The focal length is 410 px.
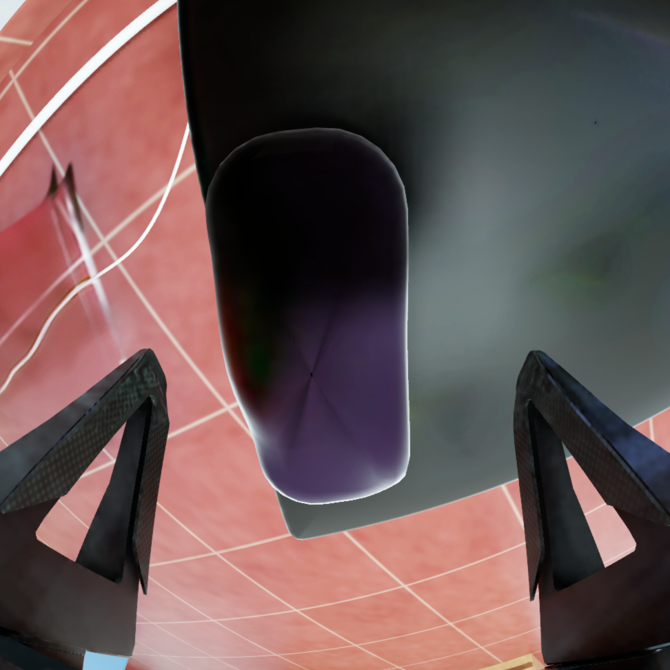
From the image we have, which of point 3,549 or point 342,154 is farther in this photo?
point 342,154

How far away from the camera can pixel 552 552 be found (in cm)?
7.8

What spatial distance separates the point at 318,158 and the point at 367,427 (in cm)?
11.6

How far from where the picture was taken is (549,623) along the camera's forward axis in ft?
0.241

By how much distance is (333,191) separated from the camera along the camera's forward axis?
0.138 meters

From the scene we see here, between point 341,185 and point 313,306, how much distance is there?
0.160 feet

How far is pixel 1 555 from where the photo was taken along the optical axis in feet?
0.145

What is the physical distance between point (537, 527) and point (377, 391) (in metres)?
0.107

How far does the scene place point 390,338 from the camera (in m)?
0.176

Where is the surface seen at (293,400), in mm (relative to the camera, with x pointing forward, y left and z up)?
(183, 19, -29)

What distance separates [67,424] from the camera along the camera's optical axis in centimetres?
6.8

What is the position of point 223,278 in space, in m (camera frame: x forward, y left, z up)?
(0.168, 0.047, 0.023)

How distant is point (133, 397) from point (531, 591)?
107 mm

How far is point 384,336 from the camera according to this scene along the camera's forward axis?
17.5 centimetres

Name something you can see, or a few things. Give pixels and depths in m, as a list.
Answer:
- dark pouch [289,254]: 0.150 m

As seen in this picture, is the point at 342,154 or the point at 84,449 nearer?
the point at 84,449

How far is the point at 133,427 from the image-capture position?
3.78 inches

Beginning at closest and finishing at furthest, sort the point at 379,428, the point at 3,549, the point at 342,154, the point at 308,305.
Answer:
the point at 3,549 → the point at 342,154 → the point at 308,305 → the point at 379,428
